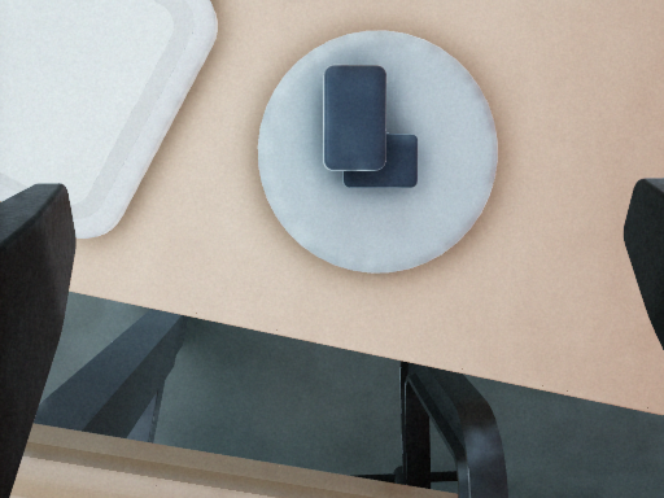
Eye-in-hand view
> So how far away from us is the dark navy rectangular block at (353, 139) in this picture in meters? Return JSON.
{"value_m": 0.220}
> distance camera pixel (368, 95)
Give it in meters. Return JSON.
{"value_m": 0.219}
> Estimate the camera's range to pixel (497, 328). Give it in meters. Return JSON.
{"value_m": 0.251}
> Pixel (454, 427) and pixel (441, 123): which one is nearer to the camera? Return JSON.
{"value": "pixel (441, 123)"}
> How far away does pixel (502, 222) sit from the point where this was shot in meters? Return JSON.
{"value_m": 0.248}
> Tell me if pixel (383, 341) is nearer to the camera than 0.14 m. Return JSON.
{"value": false}
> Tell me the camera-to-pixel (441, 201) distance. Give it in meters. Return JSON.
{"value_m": 0.235}
